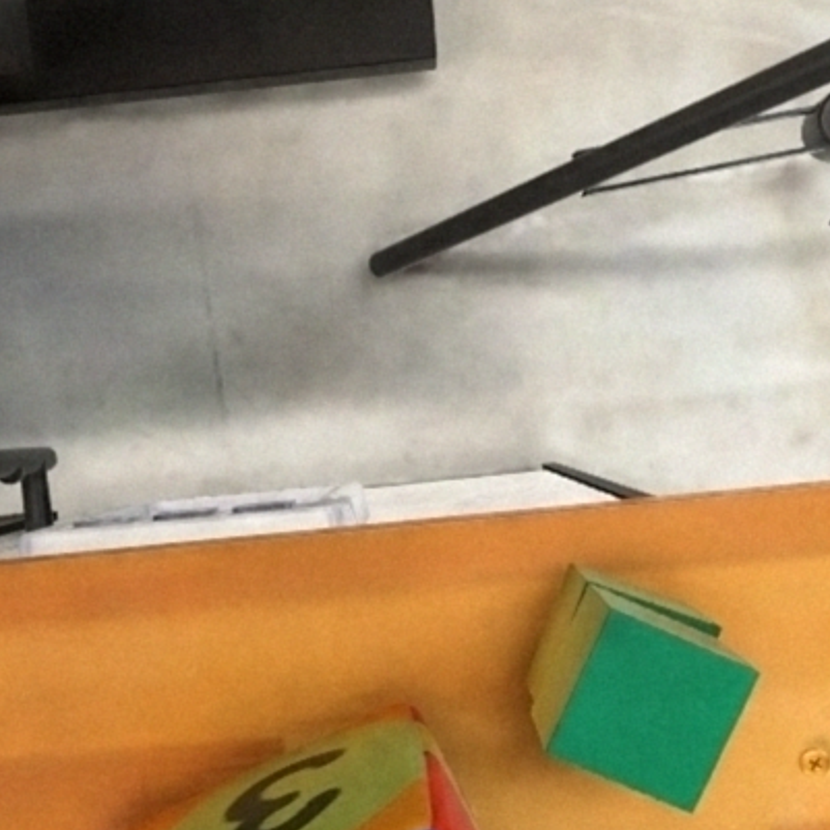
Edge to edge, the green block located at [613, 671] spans 1.5 inches.
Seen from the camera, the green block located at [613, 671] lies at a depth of 8.3 inches.
